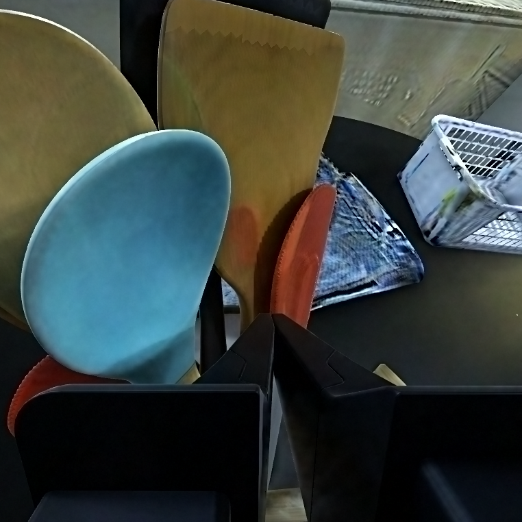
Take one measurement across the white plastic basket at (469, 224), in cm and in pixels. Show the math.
True span ≈ 21.5 cm
Edges: (490, 251), (502, 128)
Span in the image = sqrt((502 - 490)^2 + (251 - 128)^2) = 124 px
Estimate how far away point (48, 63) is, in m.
0.064
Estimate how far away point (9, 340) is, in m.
0.272
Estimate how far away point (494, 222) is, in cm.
54.9
